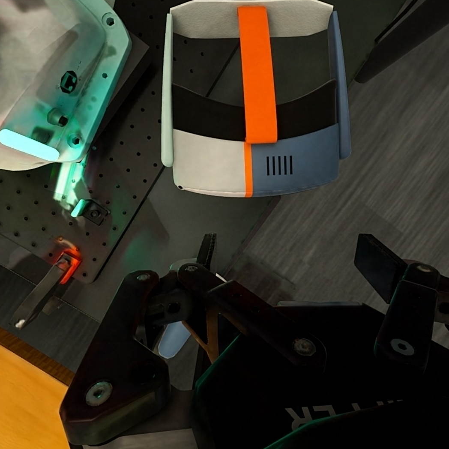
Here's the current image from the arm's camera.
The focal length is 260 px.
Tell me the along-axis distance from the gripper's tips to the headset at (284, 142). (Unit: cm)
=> I'd say 7.7 cm.
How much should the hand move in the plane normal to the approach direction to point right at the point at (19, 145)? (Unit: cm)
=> In the gripper frame, pointing the fingers straight at the point at (19, 145) calls for a shift of 22.2 cm to the left and 5.1 cm up.
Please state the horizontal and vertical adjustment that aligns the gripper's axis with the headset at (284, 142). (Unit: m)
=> Move 0.012 m to the right and 0.054 m up.
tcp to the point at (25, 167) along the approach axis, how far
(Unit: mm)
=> Roughly 143 mm.
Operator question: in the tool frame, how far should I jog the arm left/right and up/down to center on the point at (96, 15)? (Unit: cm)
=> Aligning the claw with the point at (96, 15) in the tool frame takes 17.7 cm to the left and 17.7 cm up.
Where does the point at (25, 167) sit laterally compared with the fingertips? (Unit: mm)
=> Just about 264 mm to the left.
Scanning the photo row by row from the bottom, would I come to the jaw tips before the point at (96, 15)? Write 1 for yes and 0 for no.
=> 1.
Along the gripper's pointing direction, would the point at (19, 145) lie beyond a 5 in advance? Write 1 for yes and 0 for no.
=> 0
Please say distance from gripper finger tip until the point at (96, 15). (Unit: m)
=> That's about 0.308 m.
